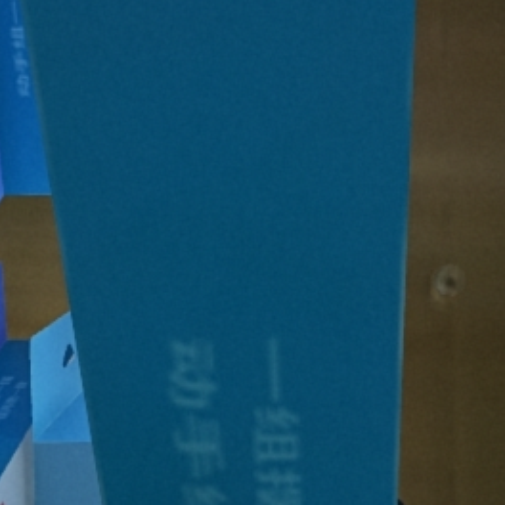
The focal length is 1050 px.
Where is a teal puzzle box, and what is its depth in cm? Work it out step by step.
Position in the image: (251, 362)
Opposite edges: (65, 278), (407, 218)
Size in the image = sqrt((407 - 65)**2 + (278 - 218)**2) = 347 px
True size ~ 2.6 cm
Depth = focal length * true size / size in the image = 1050 * 2.6 / 347 = 7.9 cm
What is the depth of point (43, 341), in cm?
29.9
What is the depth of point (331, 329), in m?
0.083
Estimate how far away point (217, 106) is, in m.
0.073
